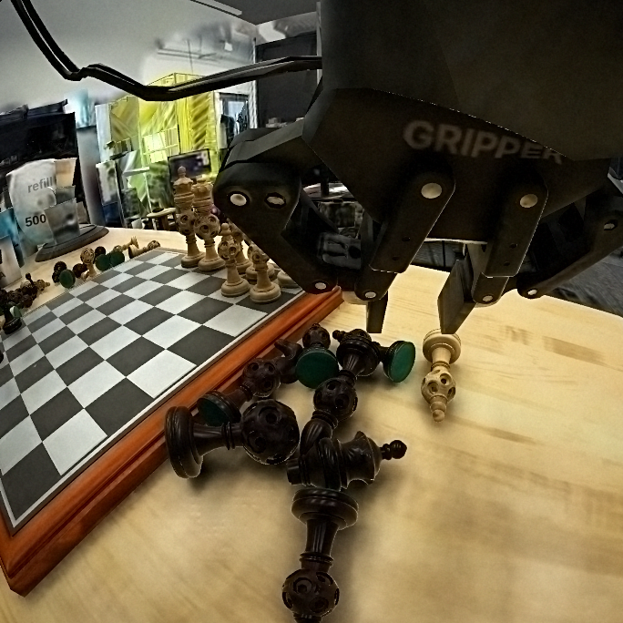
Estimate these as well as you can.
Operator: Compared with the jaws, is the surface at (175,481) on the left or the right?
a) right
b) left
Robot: b
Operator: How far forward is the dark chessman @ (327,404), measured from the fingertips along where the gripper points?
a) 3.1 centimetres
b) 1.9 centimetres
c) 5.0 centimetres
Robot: a
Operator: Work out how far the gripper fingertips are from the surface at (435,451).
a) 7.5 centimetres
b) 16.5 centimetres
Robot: a
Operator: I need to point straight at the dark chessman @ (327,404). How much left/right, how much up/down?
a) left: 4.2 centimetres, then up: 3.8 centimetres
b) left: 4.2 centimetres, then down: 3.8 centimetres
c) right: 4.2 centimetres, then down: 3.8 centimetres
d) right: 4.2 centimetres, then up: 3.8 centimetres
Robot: b
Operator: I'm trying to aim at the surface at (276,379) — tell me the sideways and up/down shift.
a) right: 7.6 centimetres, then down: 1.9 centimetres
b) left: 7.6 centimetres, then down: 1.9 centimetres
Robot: b
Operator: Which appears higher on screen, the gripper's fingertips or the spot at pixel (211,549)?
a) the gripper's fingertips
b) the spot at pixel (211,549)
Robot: a
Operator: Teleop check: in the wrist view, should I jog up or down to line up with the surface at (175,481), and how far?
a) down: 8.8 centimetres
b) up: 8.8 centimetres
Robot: a
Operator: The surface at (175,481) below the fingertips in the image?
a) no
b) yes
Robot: b
